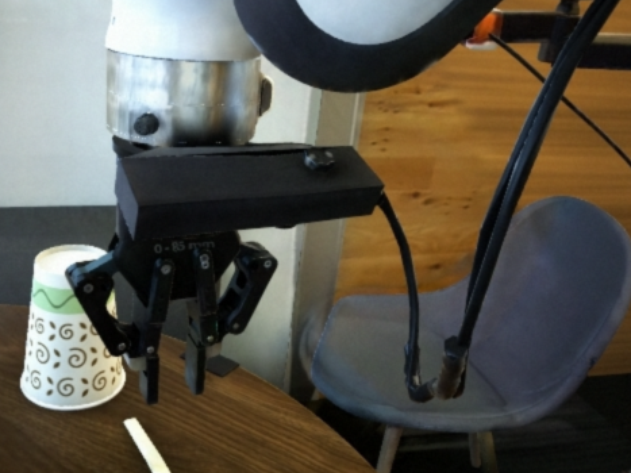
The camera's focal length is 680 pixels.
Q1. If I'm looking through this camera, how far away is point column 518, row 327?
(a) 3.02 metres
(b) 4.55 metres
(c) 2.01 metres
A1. (c)

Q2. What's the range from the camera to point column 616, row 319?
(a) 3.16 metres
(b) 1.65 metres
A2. (b)

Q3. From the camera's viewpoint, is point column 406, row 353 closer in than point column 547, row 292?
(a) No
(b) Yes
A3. (b)

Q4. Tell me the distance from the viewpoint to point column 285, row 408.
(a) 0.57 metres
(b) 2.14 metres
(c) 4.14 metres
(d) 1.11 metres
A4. (a)

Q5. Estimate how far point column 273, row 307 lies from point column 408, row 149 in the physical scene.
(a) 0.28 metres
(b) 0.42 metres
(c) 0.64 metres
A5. (c)

